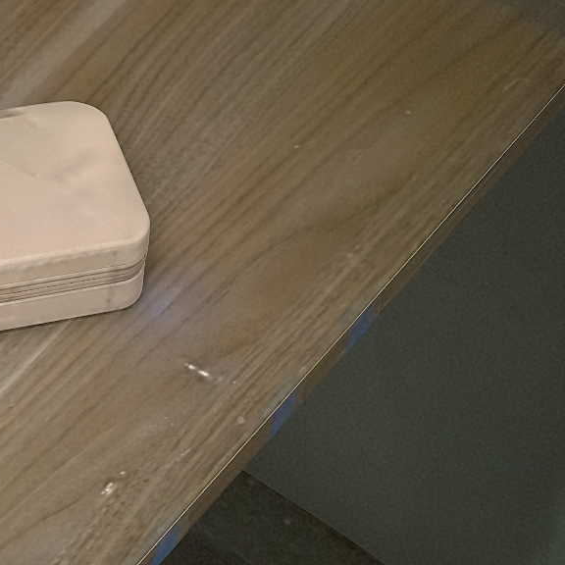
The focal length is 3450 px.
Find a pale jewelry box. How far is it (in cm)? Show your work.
Pixel: (7, 248)
Opposite edges: (16, 106), (54, 320)
Apparent size = √((54 − 16)² + (320 − 106)²) = 217 px
Physical size ≈ 11.1 cm
Depth = focal length × physical size ÷ apparent size = 3450 × 11.1 ÷ 217 = 176.5 cm
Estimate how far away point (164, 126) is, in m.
1.78
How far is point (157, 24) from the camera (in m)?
1.82
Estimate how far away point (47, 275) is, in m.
1.66
